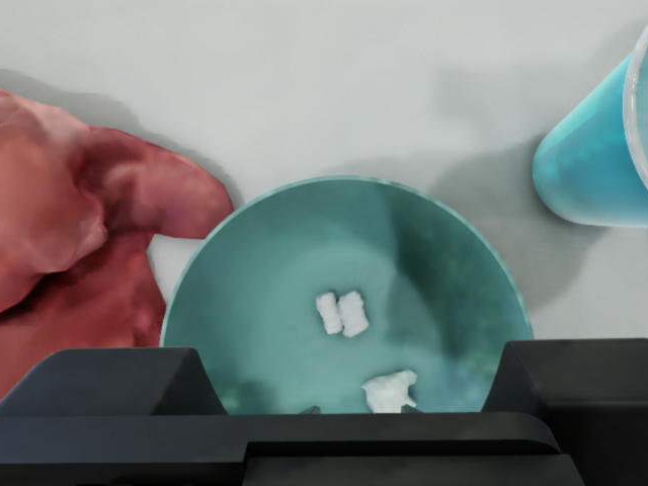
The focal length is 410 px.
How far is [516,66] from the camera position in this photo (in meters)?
0.241

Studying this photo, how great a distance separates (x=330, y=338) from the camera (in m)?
0.249

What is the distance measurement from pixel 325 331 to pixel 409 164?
0.114 metres

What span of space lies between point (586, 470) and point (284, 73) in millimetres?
257

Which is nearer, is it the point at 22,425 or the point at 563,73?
the point at 22,425

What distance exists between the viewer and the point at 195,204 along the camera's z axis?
0.239 m

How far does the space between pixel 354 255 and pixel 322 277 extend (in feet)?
0.079

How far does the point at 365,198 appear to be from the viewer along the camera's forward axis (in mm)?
209

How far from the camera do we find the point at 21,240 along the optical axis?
19.0 cm

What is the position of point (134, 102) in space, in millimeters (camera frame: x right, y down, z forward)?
(-121, -90, 269)

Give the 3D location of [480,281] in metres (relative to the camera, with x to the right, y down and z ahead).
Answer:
(0.080, 0.020, 0.205)

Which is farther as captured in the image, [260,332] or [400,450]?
[260,332]

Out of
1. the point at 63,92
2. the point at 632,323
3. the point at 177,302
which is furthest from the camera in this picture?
the point at 63,92

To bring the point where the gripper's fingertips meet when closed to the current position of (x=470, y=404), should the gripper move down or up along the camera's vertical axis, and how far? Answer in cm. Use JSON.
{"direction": "down", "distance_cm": 2.2}

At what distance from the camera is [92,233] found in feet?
0.681

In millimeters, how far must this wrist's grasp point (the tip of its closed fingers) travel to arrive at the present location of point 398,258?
107

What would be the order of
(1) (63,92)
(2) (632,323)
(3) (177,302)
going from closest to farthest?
(3) (177,302), (2) (632,323), (1) (63,92)

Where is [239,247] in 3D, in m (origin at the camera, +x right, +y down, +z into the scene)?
(-0.044, 0.002, 0.218)

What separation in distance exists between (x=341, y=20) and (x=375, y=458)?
0.268 metres

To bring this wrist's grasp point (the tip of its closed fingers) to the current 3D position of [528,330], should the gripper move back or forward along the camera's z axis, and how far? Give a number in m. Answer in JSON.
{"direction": "forward", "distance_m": 0.020}

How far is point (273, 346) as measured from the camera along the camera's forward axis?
0.250 m

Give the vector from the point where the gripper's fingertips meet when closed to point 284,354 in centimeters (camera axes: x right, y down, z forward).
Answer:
(-3.8, 0.3, 9.7)

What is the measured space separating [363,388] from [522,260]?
12.1 centimetres

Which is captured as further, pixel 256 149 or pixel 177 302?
pixel 256 149

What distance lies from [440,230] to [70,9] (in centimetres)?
27.5

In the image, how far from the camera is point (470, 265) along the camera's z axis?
0.206m

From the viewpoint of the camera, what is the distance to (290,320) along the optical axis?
251 mm
